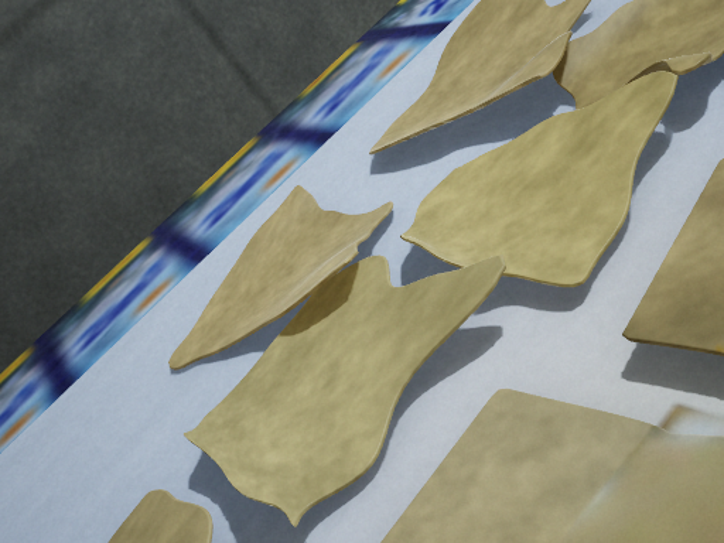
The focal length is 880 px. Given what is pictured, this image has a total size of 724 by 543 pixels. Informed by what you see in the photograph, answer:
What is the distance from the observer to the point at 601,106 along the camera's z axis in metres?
0.241

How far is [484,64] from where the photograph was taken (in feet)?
1.100

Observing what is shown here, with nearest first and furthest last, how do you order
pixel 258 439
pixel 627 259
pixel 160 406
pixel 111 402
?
pixel 627 259 → pixel 258 439 → pixel 160 406 → pixel 111 402

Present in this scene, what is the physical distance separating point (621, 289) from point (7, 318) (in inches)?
26.22

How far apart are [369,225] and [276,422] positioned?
0.265 feet

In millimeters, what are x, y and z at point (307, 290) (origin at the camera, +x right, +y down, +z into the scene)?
(-16, 6, 258)

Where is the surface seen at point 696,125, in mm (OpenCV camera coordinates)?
(87, -38, 228)

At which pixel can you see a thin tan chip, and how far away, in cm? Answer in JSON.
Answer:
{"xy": [284, 279], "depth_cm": 30.5}

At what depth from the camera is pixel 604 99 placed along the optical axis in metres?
0.242

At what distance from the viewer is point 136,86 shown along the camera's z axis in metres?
0.786

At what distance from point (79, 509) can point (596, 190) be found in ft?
0.601

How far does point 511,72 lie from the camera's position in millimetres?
318

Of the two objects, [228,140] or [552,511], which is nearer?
[552,511]

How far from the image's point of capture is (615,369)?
7.13 inches

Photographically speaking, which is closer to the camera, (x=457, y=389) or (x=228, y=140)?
(x=457, y=389)

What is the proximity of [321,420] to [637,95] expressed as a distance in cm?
11.8

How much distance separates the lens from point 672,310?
172 millimetres

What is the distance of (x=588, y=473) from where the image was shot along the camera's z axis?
0.523 ft
